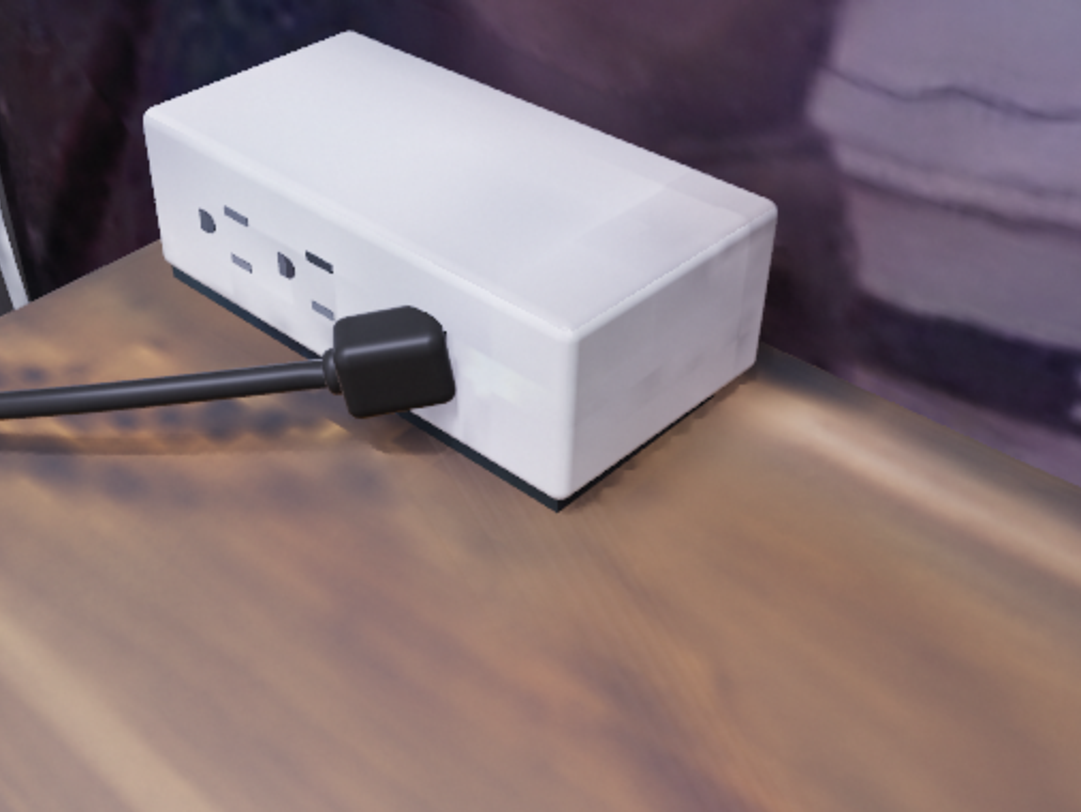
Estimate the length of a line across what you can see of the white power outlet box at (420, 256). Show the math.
Actual span ≈ 15.1 cm
Edges: (147, 146), (728, 382)
Apparent span = √((728 − 147)² + (382 − 146)²) = 627 px
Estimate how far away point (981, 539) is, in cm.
28.7
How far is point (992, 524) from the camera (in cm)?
29.0
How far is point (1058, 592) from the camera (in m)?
0.28
